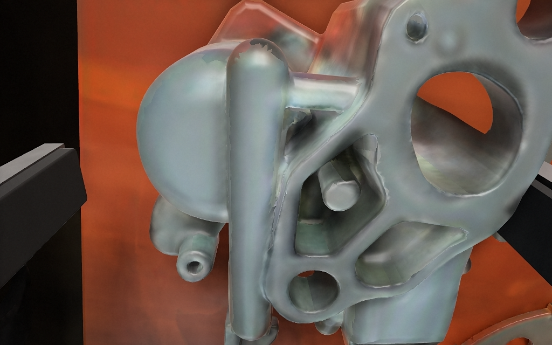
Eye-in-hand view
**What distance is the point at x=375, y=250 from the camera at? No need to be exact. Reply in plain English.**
From the viewpoint of this photo, the point at x=375, y=250 is 7 centimeters away.

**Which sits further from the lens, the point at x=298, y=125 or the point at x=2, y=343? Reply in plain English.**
In terms of distance to the camera, between the point at x=2, y=343 and the point at x=298, y=125 the larger belongs to the point at x=2, y=343.

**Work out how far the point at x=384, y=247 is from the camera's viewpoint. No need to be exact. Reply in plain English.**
The point at x=384, y=247 lies at roughly 7 centimeters from the camera.

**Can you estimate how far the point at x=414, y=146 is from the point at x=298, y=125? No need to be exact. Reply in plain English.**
The real-world distance between the point at x=298, y=125 and the point at x=414, y=146 is approximately 3 centimeters.

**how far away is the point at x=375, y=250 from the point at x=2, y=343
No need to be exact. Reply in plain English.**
The point at x=2, y=343 and the point at x=375, y=250 sit about 28 centimeters from each other.

